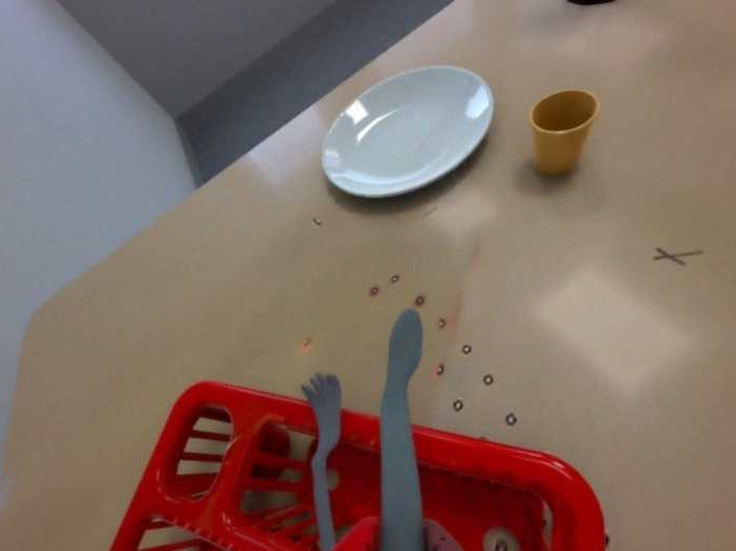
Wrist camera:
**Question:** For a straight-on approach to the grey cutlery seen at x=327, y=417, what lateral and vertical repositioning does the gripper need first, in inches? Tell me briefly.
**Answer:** Go 1.4 inches to the left and 0.6 inches up.

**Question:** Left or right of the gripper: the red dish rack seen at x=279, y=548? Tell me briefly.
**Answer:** Left, judging by the image.

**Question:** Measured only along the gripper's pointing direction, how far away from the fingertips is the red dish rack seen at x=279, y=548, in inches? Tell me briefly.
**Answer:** That'd be 1.9 inches.

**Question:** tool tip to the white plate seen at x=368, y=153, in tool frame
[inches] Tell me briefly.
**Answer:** You'd move 0.9 inches to the left, 10.0 inches up and 10.8 inches forward.

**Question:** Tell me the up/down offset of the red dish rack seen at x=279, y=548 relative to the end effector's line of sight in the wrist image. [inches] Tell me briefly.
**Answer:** Nudge it 2.0 inches down.

